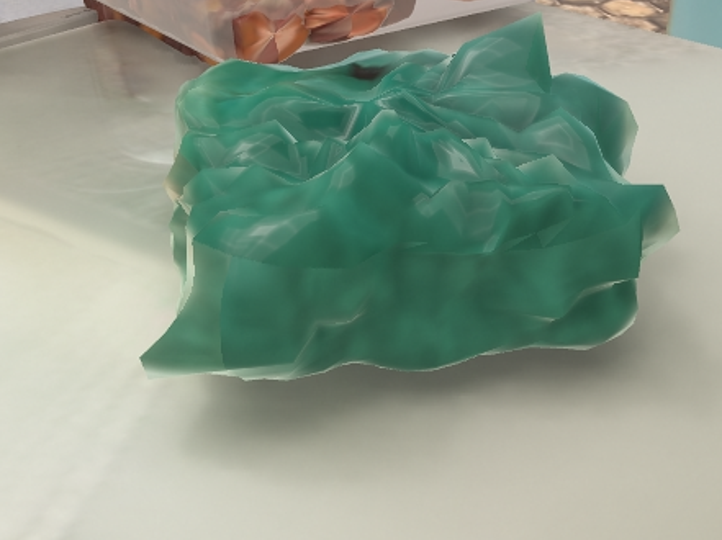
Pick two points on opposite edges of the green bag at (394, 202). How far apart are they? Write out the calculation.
Actual span ≈ 18.5 cm
Edge pixels: (171, 232), (625, 172)
Span in the image = √((625 - 171)² + (232 - 172)²) = 458 px
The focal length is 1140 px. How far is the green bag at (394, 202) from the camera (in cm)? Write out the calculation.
Distance from the camera = focal length · actual span / span in the image = 1140 · 18.5 / 458 = 46.0 cm
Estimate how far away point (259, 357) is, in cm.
39.1
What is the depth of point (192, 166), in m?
0.474
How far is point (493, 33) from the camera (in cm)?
49.7
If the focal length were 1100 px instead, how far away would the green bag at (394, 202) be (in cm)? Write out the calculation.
Distance from the camera = focal length · actual span / span in the image = 1100 · 18.5 / 458 = 44.4 cm
